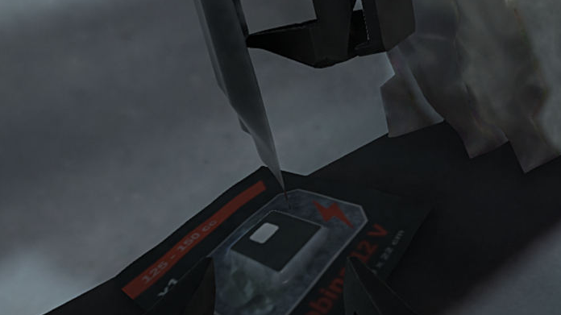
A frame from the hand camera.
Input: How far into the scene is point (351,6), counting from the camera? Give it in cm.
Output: Around 17.0 cm.
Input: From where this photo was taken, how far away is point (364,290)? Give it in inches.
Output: That's 3.5 in.
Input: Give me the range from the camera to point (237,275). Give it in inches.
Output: Depth: 12.6 in.
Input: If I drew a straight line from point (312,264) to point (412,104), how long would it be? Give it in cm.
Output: Straight line: 27.0 cm.
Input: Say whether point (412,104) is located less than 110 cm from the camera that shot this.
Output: yes
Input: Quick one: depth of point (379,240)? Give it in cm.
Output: About 32.0 cm.
